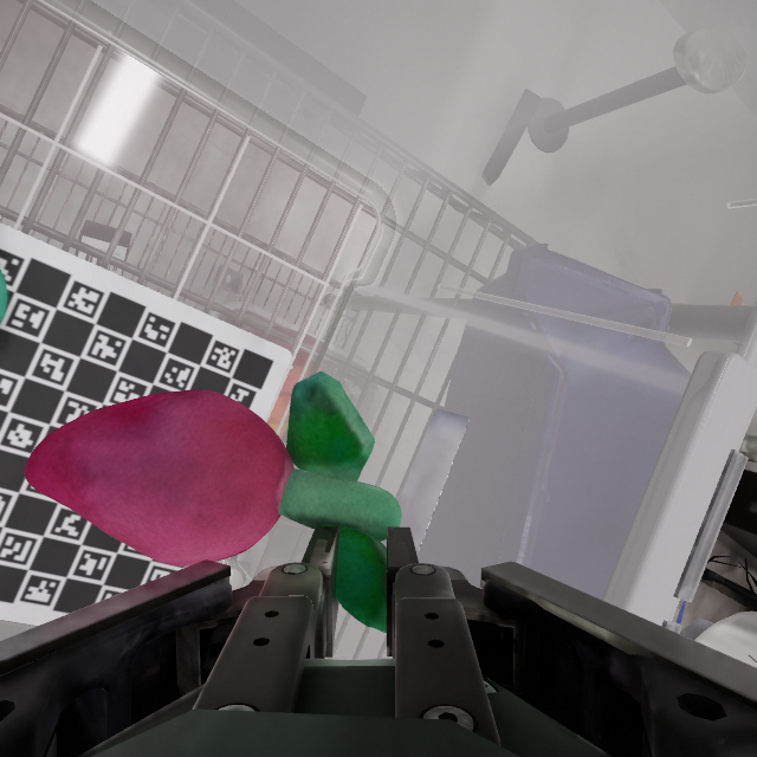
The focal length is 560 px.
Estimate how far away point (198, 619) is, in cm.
10.8
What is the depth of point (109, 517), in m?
0.155
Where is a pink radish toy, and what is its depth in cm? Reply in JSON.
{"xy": [205, 467], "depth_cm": 15.3}
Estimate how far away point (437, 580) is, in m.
0.117
